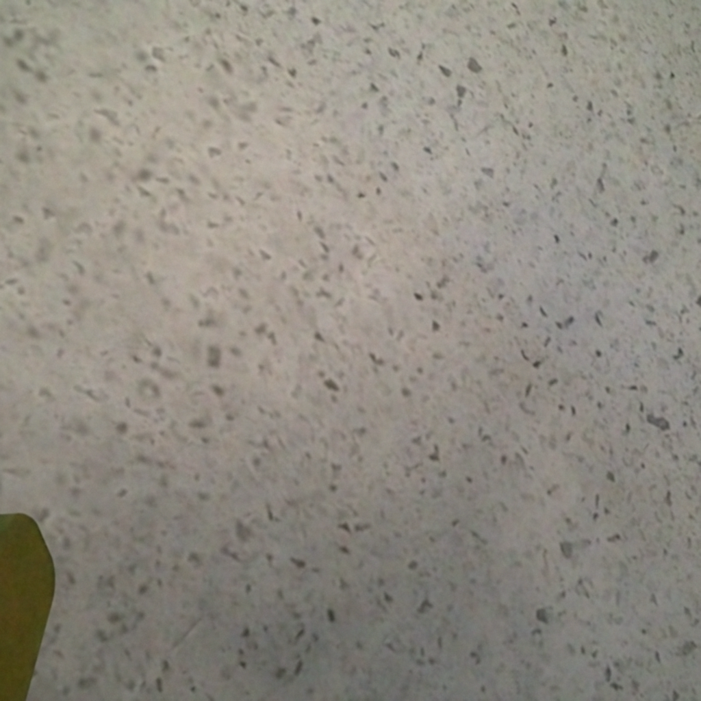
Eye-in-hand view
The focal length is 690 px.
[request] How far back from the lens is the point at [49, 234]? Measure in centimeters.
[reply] Approximately 15.2 centimeters.
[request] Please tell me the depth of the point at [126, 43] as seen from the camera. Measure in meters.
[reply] It's about 0.162 meters away.
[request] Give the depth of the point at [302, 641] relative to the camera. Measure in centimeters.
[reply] 15.6 centimeters from the camera.
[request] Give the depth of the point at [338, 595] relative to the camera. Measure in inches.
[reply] Roughly 6.3 inches from the viewpoint.
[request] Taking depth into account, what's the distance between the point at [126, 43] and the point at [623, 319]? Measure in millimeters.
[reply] They're about 145 millimeters apart.
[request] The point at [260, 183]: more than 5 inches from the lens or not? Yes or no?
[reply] Yes
